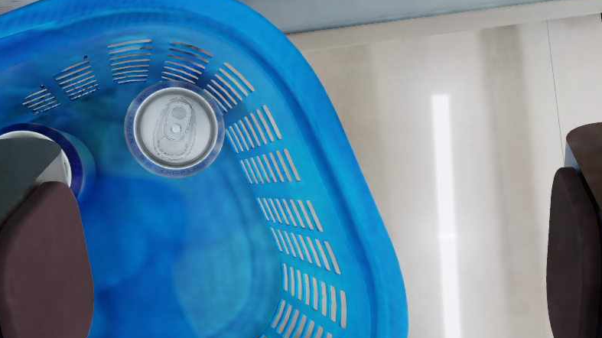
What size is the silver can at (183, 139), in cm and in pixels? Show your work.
Actual size: about 6.5 cm
Opposite edges: (138, 94), (209, 165)
Apparent size = sqrt((209 - 138)^2 + (165 - 94)^2) = 100 px
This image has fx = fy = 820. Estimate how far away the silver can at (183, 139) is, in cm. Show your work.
Distance = focal length * actual size / apparent size = 820 * 6.5 / 100 = 53.3 cm
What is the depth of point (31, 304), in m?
0.121
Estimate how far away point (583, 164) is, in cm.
12.9
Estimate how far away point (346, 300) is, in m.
0.536
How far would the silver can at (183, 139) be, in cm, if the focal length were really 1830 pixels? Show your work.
Distance = focal length * actual size / apparent size = 1830 * 6.5 / 100 = 119.0 cm
